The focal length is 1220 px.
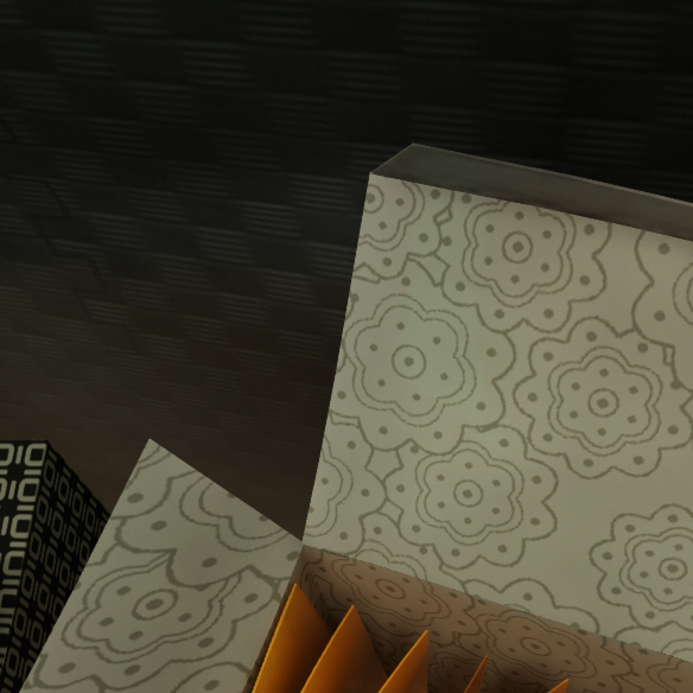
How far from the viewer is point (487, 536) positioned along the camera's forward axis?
0.213m

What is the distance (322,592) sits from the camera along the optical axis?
0.804ft

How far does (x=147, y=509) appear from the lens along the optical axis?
0.675 feet

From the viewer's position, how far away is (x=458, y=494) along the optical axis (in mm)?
214

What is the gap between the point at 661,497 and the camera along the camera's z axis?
202mm

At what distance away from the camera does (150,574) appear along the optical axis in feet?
0.670

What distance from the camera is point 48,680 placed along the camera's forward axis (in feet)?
0.623

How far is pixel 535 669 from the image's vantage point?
0.237 meters

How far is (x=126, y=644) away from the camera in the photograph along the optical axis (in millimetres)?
200

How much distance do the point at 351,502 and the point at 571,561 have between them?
4.0 cm

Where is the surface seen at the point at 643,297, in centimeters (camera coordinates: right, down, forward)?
(4.6, -0.7, 19.9)

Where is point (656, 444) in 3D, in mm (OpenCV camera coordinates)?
(49, 16, 201)

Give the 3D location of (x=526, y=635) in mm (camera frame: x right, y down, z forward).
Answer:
(32, 52, 223)
